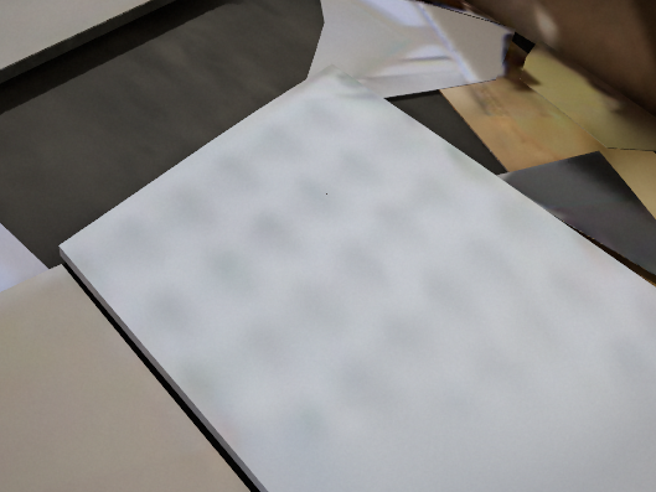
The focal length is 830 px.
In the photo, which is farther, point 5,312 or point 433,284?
point 433,284

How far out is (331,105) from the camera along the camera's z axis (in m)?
0.516

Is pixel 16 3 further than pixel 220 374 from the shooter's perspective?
Yes

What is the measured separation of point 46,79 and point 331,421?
283mm

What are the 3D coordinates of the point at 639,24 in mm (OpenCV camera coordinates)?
(206, -147, 551)

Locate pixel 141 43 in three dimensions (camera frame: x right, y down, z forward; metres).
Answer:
(-0.121, -0.132, 0.546)

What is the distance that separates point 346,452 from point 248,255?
117 millimetres

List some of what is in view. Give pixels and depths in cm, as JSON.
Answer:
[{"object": "yellowish sheet", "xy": [572, 82], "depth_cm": 58.0}]

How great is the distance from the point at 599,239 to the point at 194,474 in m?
0.270

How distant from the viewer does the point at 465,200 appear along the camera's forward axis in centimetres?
48.2

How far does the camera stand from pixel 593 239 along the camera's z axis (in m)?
0.492

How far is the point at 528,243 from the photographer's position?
18.41 inches

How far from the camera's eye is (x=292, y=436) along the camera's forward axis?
372mm

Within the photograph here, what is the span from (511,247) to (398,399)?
0.123m

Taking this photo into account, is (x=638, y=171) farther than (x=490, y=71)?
No

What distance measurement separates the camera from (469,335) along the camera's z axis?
16.59 inches

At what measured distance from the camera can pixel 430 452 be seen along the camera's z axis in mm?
377

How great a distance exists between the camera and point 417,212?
0.470 metres
